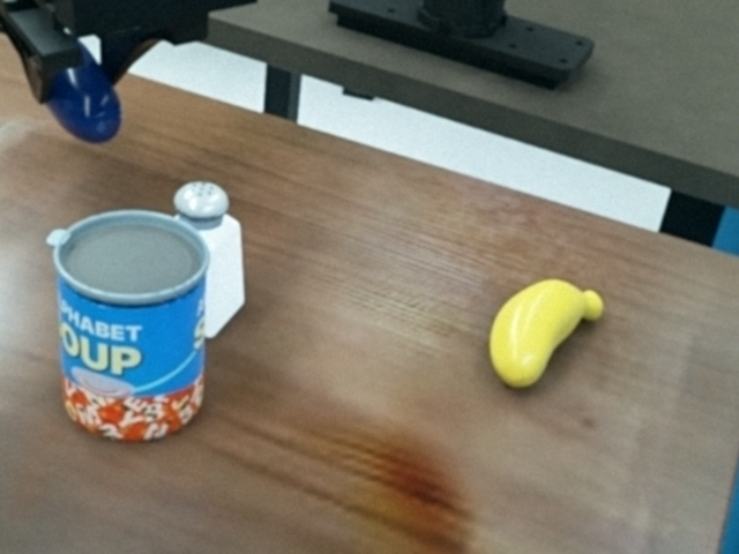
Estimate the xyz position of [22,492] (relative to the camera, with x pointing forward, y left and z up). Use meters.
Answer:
(0.498, 0.150, -0.093)

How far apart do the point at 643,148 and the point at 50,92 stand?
1.295 ft

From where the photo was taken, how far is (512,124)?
0.827 metres

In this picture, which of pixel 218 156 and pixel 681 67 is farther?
pixel 681 67

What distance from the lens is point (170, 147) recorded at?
754 mm

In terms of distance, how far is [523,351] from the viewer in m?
0.578

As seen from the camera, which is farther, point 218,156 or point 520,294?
point 218,156

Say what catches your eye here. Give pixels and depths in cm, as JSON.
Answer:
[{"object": "soup can", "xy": [158, 241], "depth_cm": 52.6}, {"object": "yellow banana", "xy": [546, 319], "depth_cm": 59.4}]

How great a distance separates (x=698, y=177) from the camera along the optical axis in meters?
0.788

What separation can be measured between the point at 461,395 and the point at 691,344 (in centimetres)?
14.5

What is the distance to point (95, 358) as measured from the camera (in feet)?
1.651

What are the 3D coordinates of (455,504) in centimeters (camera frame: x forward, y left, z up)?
(52.2, -3.9, -10.3)

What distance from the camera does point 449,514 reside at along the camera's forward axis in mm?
517

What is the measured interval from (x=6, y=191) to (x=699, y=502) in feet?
1.409

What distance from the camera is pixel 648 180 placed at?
0.804 meters

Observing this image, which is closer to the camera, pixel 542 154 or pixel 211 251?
pixel 211 251

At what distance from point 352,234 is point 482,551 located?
247 mm

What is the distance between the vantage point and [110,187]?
0.706m
